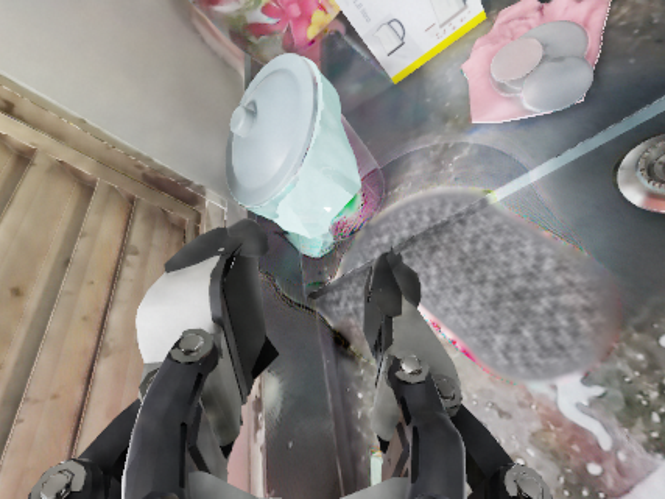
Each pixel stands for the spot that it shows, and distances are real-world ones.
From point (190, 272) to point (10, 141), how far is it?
39.6 cm

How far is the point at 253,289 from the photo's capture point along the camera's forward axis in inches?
4.23

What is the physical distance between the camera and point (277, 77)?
406mm

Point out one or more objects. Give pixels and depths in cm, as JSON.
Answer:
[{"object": "pinkish-grey disc", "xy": [531, 49], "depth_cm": 41.4}, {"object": "silver burner", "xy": [647, 161], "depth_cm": 31.9}, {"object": "grey oval disc", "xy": [556, 88], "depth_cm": 38.2}, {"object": "lidded round container", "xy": [310, 205], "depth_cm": 39.6}, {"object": "pink cloth", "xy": [539, 13], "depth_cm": 42.7}, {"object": "grey lid", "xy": [251, 172], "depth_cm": 41.0}]

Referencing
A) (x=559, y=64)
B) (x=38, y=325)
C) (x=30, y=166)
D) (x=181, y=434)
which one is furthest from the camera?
(x=559, y=64)

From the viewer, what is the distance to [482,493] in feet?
0.246

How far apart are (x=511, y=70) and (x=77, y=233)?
52.4 centimetres

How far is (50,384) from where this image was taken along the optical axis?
27.3 centimetres

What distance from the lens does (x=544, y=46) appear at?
409 millimetres

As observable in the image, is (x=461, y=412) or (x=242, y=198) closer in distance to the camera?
(x=461, y=412)

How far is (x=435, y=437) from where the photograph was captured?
64 millimetres

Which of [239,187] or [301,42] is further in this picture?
[301,42]

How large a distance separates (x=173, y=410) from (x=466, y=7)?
1.994 ft

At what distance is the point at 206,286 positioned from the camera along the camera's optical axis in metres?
0.084

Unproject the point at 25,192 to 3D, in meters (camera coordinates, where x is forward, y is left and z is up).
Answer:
(0.326, 0.285, 0.053)

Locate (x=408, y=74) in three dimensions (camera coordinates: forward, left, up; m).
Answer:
(0.569, -0.125, 0.287)

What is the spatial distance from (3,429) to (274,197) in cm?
29.1

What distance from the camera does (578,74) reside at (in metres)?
0.373
